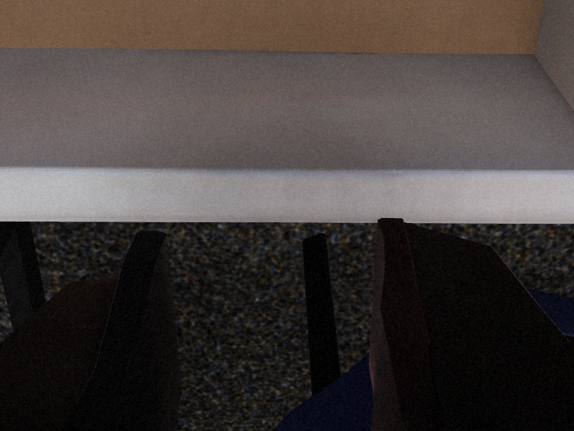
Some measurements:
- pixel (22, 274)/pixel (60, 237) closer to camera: Pixel (22, 274)
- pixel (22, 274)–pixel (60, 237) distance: 17.0 cm
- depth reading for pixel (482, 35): 23.5 cm
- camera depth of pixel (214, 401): 91.7 cm
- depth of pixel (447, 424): 6.3 cm
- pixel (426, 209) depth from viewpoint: 18.5 cm
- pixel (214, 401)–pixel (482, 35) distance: 73.8 cm
